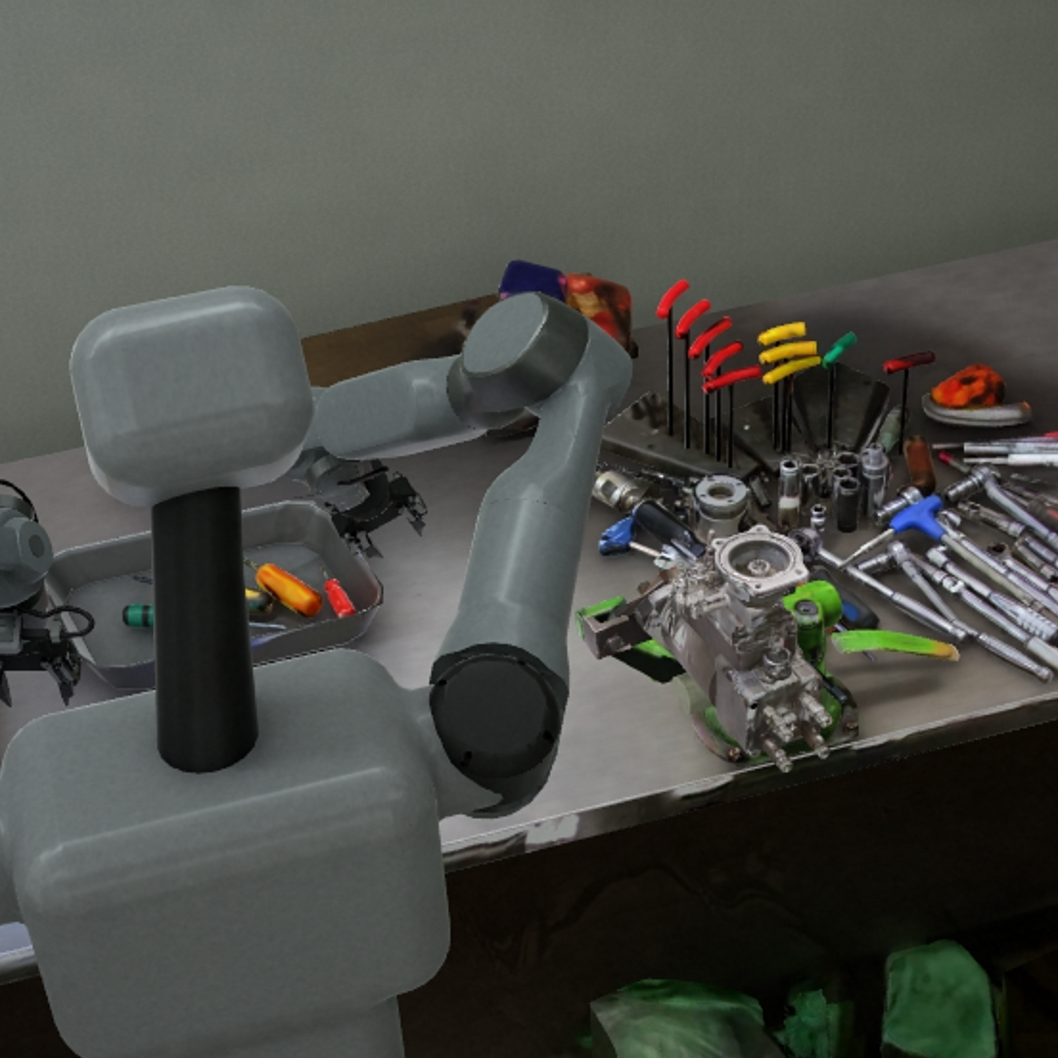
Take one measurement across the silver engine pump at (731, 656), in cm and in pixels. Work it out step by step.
True size ≈ 20.1 cm
Edge pixels: (712, 529), (747, 752)
Apparent size = sqrt((747 - 712)^2 + (752 - 529)^2) = 226 px
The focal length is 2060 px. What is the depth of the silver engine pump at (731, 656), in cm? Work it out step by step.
Distance from the camera = focal length * true size / apparent size = 2060 * 20.1 / 226 = 183.2 cm
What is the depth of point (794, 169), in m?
2.92
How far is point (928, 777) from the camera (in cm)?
320.4
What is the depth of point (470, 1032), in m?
2.89
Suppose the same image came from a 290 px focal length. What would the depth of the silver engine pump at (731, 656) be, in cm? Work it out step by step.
Distance from the camera = focal length * true size / apparent size = 290 * 20.1 / 226 = 25.8 cm
